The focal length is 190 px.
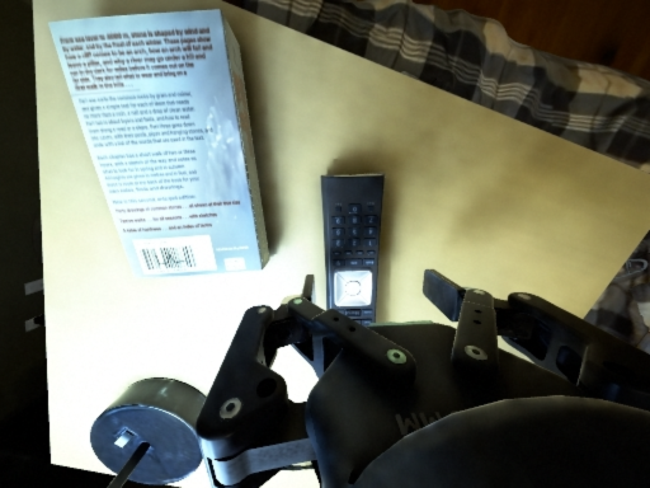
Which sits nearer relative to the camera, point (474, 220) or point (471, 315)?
point (471, 315)

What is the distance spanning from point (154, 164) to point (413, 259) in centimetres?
22.8

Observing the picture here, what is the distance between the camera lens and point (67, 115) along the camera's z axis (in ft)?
0.513

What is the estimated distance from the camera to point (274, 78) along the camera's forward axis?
0.497 feet

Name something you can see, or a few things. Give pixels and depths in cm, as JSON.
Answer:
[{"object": "lamp", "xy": [127, 446], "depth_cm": 20.8}, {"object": "book", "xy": [168, 151], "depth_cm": 13.6}, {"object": "remote control", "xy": [345, 292], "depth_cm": 17.2}]

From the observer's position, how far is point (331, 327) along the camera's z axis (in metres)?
0.077

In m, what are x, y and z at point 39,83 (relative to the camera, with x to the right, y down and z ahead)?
(-0.223, -0.126, 0.151)

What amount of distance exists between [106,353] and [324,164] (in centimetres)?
31.2

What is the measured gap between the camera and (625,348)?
0.214ft

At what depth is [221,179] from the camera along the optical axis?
0.141 metres

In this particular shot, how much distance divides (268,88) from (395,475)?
8.22 inches

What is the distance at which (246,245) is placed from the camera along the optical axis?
15.4cm

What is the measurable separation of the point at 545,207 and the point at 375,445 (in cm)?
24.8

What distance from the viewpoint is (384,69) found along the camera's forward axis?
0.495 feet

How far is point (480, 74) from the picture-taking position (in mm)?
487

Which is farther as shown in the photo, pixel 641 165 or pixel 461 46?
pixel 641 165

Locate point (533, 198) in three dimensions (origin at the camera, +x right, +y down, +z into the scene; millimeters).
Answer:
(192, -41, 177)

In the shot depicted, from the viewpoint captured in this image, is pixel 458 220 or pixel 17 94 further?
pixel 17 94
